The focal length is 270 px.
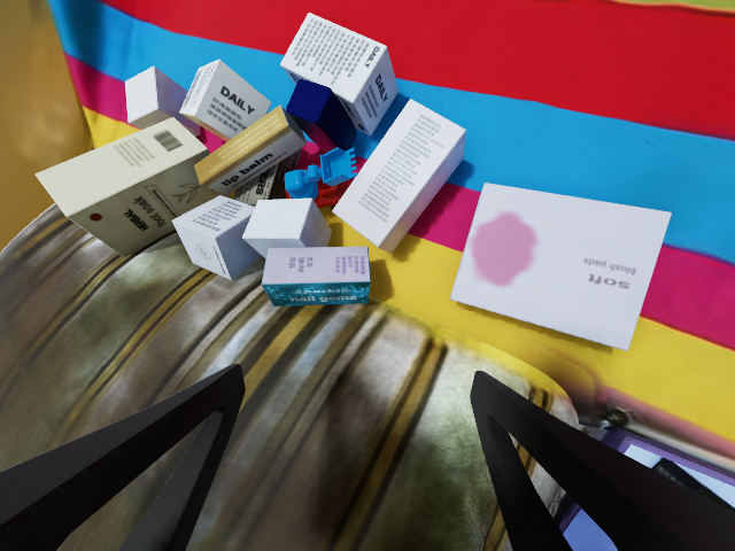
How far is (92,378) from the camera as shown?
0.173 meters

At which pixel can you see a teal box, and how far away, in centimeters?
(295, 274), 16.6 centimeters

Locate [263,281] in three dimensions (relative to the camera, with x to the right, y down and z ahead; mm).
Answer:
(-63, 4, 163)

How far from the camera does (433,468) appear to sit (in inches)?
5.33

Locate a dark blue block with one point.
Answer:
(325,108)

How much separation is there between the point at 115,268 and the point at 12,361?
0.086 meters

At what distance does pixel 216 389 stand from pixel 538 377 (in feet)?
0.586

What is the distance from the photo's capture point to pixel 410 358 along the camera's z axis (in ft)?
0.543

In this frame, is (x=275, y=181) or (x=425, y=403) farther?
(x=275, y=181)

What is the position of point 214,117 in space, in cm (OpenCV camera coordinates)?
(-10.6, -10.9, 18.5)

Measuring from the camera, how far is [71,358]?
18.1 centimetres

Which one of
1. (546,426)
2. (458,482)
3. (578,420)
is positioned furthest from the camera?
(578,420)

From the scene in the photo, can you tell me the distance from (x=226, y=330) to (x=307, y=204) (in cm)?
9.9

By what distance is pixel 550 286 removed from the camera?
0.463 ft

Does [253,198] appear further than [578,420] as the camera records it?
Yes

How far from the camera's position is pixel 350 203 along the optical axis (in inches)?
6.84

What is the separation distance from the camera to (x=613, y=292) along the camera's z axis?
133 mm

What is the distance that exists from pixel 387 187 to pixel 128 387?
204mm

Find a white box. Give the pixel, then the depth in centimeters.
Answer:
[227,256], 18.6 centimeters

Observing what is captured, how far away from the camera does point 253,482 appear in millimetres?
139
